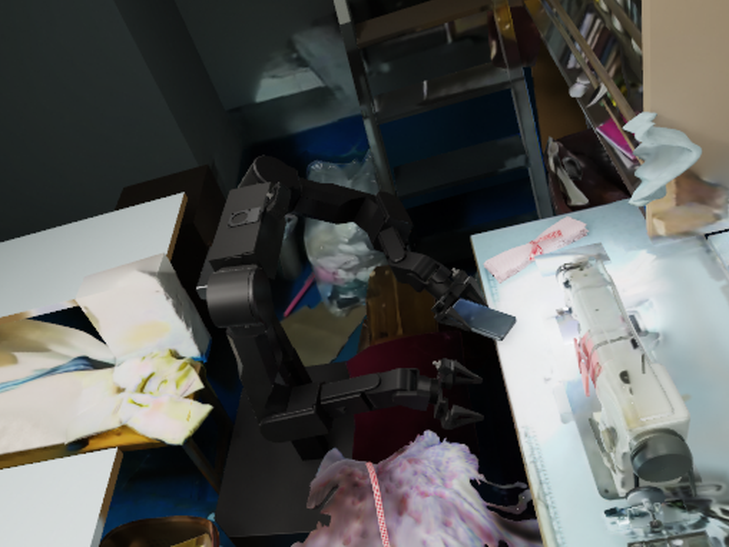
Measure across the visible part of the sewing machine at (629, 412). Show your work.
Physical span ≈ 56.0 cm
Edges: (578, 246), (664, 523)
Span in the image = sqrt((664 - 578)^2 + (523 - 246)^2) = 290 px
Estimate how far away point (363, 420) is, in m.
1.91
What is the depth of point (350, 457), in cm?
205.6
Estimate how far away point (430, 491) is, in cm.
142.4
